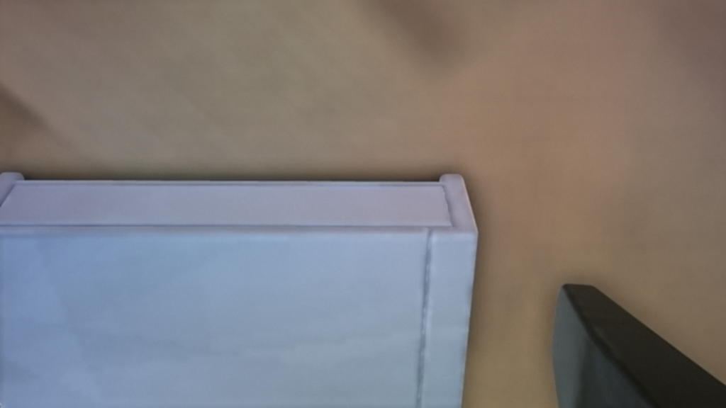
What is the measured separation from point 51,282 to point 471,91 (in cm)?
5.4

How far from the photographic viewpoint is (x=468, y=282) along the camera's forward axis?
0.101 m

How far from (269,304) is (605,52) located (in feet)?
0.164

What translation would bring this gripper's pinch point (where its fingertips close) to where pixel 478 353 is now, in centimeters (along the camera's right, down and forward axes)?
(3.2, 0.5, 1.7)

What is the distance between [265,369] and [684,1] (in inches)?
2.62

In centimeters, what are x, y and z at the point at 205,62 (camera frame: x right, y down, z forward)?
(-1.9, -1.7, 10.3)

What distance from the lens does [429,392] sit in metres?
0.109

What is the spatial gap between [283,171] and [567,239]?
0.039 meters

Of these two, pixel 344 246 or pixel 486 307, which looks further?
pixel 486 307

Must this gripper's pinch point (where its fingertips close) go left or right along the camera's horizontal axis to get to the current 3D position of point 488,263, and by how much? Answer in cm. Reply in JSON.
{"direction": "right", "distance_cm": 3.3}

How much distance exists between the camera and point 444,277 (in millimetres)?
101

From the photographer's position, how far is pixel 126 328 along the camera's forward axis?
0.338 feet

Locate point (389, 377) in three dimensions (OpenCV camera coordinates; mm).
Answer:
(3, 22, 108)

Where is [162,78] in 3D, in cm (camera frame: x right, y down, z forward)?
(-2.4, -1.5, 10.4)

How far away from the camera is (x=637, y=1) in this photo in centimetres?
10.1

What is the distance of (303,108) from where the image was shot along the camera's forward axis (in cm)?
10.6

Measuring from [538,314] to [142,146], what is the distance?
59 millimetres

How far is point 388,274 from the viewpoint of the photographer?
10.0 centimetres

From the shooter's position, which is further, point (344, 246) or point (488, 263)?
point (488, 263)

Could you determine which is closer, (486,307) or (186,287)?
(186,287)

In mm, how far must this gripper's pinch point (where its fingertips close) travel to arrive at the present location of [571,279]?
46

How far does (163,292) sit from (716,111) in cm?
7.1

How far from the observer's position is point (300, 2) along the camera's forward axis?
10.0 cm

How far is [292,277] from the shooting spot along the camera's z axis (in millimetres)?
100
